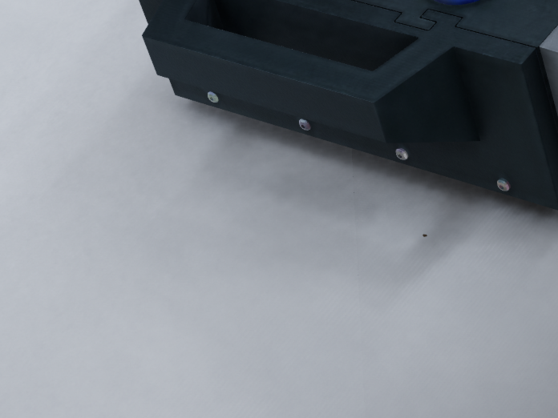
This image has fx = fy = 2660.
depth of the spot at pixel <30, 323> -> 106.9 cm
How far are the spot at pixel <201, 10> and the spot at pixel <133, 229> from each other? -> 10.0 cm
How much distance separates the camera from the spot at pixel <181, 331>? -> 104.1 cm
